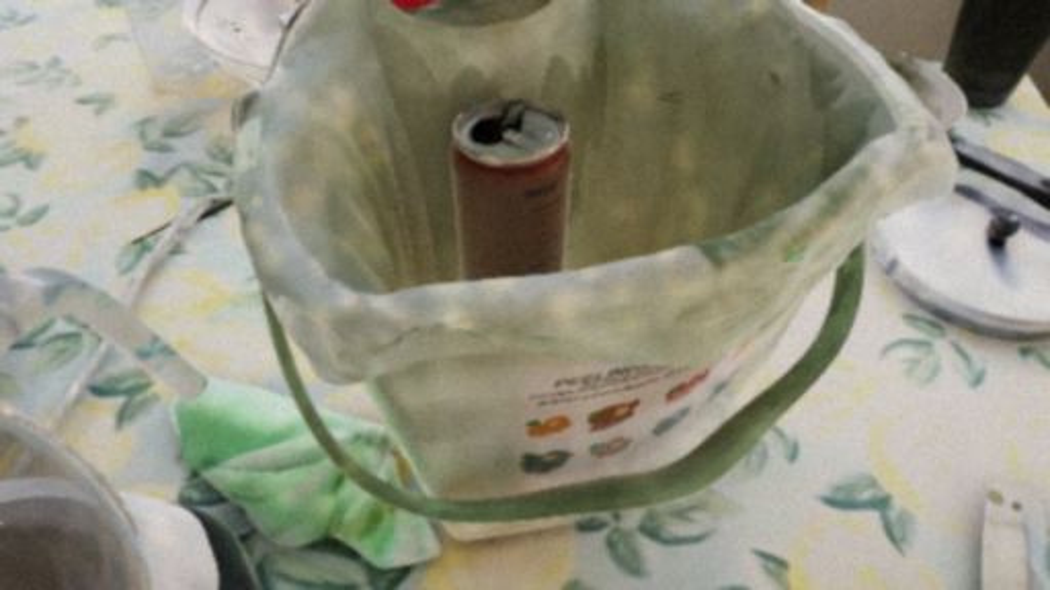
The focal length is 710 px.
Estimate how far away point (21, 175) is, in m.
0.62
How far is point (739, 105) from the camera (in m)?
0.37
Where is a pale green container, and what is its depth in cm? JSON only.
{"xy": [731, 207], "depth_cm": 40.4}
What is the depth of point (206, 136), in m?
0.66
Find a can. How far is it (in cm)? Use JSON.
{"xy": [519, 164], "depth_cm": 30.8}
